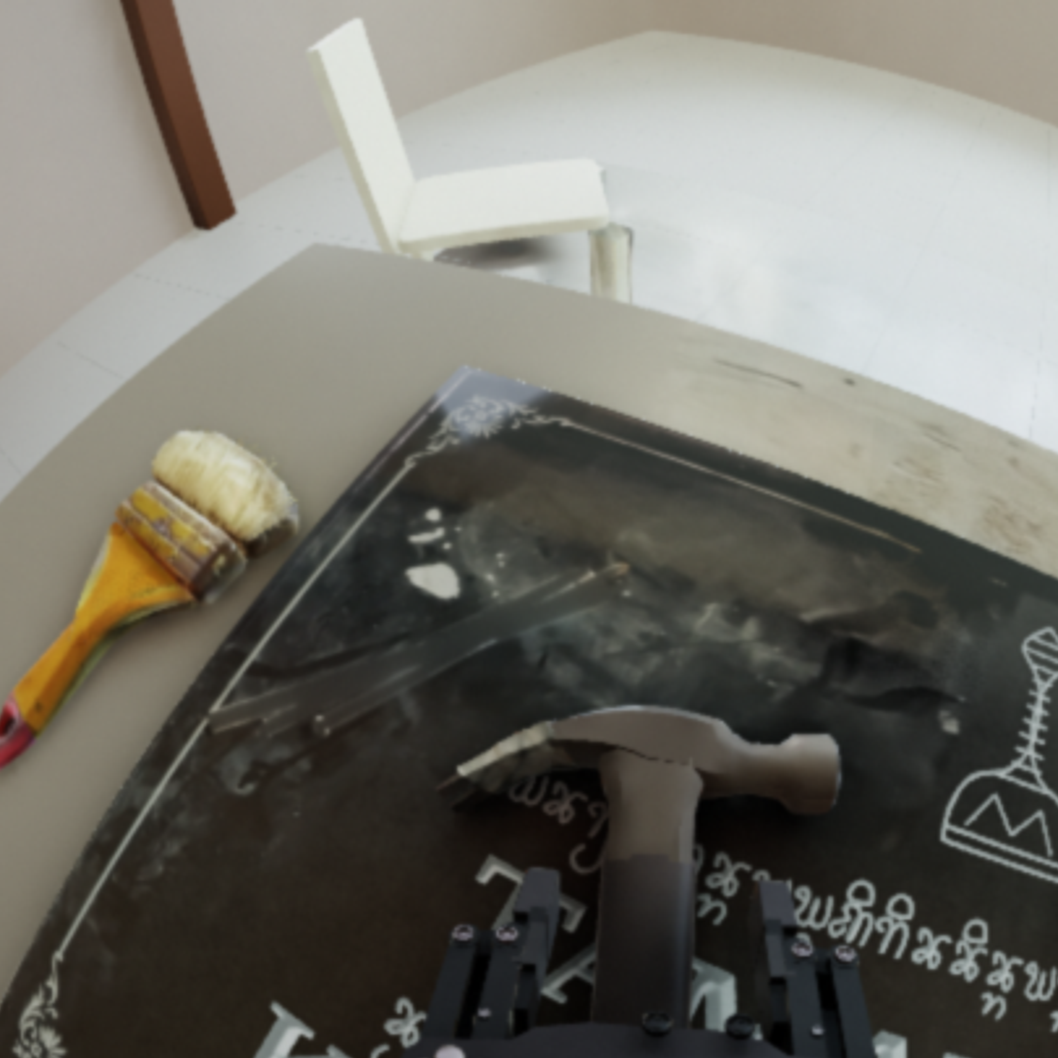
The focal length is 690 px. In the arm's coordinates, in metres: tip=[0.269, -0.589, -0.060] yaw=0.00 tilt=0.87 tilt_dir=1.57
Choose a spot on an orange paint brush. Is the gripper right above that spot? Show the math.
Orange paint brush: pixel (194, 560)
Where the gripper would land: (654, 906)
Offset right in the image ≈ -0.225 m
Offset up in the image ≈ 0.127 m
Image right, in the arm's axes = (cos(yaw), sin(yaw)) = (cos(0.00), sin(0.00)) = (1.000, 0.000)
Image up, in the arm's axes = (-sin(yaw), cos(yaw)) = (0.000, 1.000)
Move = offset right × image right + offset up × image up = -0.225 × (1.000, 0.000) + 0.127 × (0.000, 1.000) = (-0.225, 0.127) m
Target = tip + move = (0.269, -0.589) + (-0.225, 0.127) = (0.044, -0.462) m
Distance to move = √((-0.225)² + 0.127²) = 0.258 m
Lined up (within 0.02 m)? 0.258 ≥ 0.02, so no
